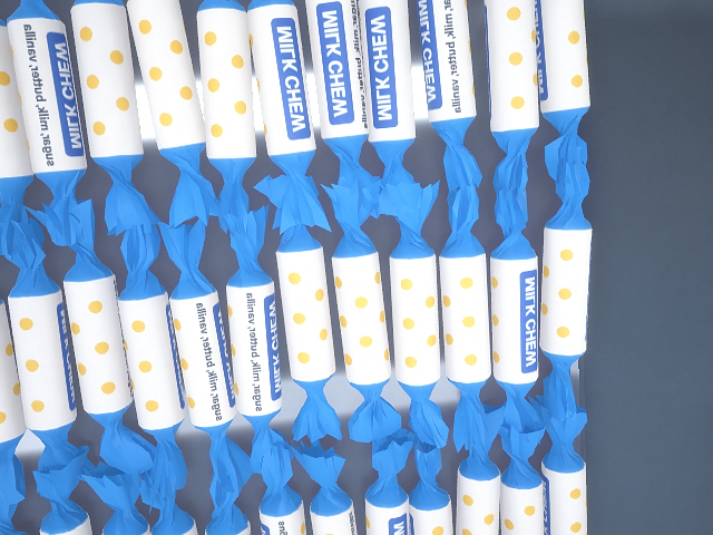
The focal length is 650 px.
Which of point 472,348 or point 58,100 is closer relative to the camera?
point 58,100

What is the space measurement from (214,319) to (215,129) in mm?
47

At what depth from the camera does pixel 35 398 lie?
16.1 cm

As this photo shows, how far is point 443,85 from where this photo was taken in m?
0.16

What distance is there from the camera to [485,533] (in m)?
0.18

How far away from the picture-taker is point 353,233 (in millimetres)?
167

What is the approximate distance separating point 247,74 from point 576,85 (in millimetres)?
81

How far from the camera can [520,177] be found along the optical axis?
0.553ft

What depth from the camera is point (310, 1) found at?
154mm

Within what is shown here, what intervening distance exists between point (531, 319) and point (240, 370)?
0.255ft

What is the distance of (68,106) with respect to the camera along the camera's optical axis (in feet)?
0.50

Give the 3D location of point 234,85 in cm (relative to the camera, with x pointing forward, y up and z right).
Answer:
(15.4, 4.3, -2.9)

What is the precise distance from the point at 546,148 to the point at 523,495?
0.313 feet

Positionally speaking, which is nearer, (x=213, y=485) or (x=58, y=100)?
(x=58, y=100)

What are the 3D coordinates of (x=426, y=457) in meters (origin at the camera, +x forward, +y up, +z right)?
(0.176, -0.051, 0.019)

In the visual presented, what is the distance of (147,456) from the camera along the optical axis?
0.17 metres

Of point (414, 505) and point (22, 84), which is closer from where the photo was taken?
point (22, 84)

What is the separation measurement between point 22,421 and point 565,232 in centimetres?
14.8

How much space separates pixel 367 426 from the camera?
177 mm

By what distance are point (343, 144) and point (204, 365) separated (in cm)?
6.5

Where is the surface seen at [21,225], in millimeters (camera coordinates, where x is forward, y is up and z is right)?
(155, 10, -80)
